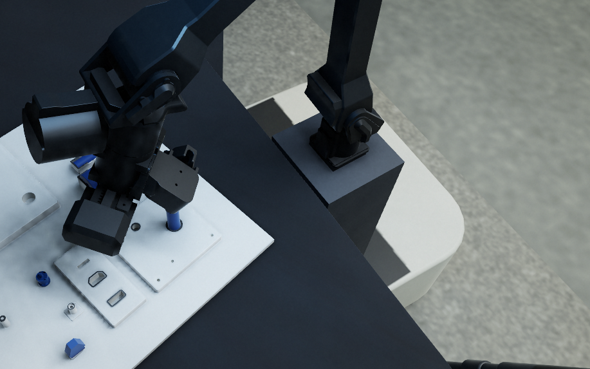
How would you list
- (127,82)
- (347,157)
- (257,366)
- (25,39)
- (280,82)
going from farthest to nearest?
(280,82) → (25,39) → (347,157) → (257,366) → (127,82)

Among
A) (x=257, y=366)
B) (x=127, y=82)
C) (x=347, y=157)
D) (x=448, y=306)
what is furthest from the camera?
(x=448, y=306)

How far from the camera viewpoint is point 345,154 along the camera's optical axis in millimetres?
855

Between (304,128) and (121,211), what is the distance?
0.349 metres

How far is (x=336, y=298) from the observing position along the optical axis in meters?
0.752

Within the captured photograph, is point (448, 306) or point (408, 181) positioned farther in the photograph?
point (448, 306)

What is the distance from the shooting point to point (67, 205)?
775 mm

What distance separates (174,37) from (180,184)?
0.187 meters

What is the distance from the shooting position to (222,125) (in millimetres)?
889

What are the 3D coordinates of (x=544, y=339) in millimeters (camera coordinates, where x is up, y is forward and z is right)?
(-428, 1697, 689)

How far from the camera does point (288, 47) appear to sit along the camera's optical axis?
224.6cm

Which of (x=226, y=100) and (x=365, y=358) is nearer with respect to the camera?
(x=365, y=358)

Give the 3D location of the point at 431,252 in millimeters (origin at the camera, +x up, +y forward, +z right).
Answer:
(-165, 1470, 328)

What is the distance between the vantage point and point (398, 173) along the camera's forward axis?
0.910 m

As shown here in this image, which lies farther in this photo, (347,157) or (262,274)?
(347,157)

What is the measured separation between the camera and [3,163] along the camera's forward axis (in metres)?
0.785

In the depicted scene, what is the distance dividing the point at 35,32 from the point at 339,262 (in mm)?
615

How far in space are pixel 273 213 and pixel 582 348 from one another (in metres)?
1.273

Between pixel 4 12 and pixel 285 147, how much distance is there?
1.736 ft

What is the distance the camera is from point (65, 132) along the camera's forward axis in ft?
1.729

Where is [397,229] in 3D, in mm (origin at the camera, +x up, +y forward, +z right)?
(-111, 1497, 253)

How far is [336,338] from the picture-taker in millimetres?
722

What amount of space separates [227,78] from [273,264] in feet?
4.773
